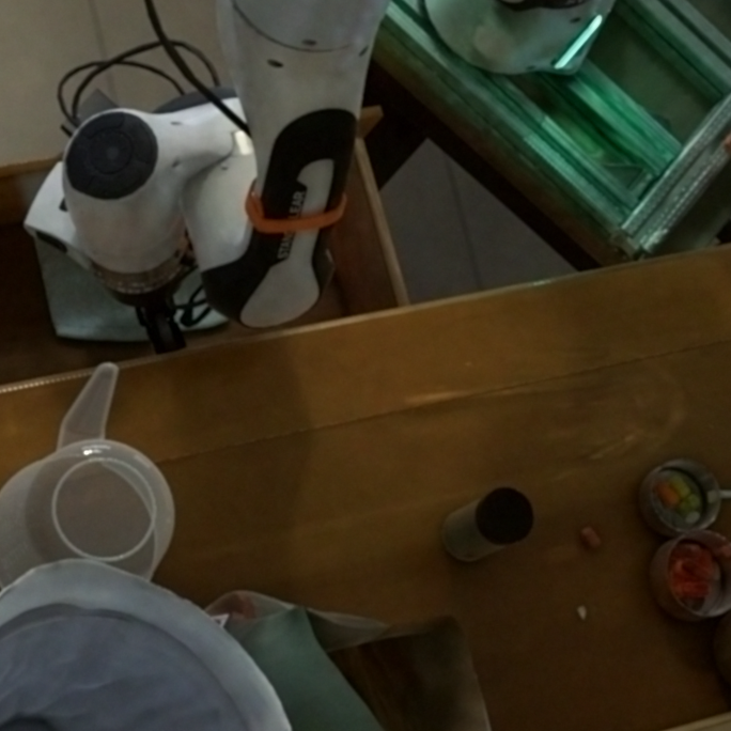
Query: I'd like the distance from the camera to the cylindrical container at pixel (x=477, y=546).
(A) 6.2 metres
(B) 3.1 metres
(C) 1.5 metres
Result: C
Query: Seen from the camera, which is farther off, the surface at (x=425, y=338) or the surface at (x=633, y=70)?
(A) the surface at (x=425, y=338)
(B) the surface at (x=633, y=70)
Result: B
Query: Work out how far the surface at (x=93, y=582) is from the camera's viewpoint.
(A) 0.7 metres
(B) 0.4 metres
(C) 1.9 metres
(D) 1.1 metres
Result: D
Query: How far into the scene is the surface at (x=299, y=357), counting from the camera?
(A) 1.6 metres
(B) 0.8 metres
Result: A
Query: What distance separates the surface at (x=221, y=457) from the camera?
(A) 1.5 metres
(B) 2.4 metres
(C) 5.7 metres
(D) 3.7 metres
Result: A
